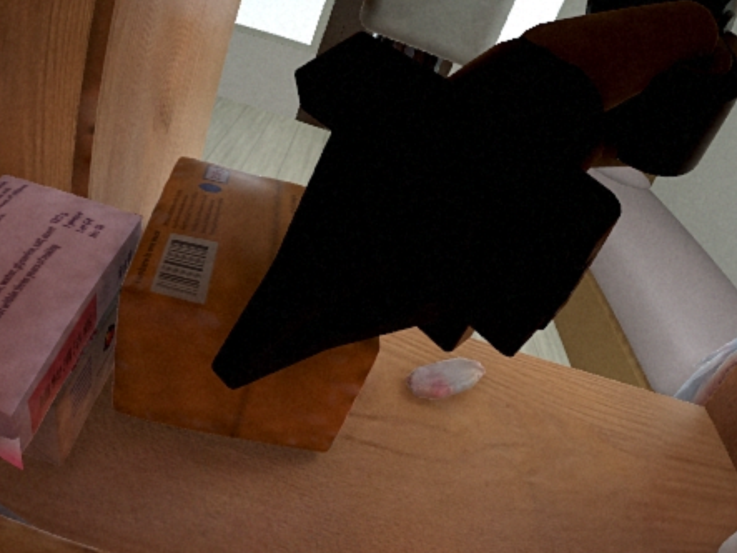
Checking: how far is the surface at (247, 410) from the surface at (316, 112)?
Approximately 10.8 cm
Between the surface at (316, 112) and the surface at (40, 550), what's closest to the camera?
The surface at (40, 550)
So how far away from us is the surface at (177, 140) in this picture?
Approximately 52.7 cm
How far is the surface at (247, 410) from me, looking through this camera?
Approximately 19.1 cm
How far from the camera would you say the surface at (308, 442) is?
Approximately 20.6 cm
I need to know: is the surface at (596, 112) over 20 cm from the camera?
Nope
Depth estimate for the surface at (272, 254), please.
Approximately 19.9 cm
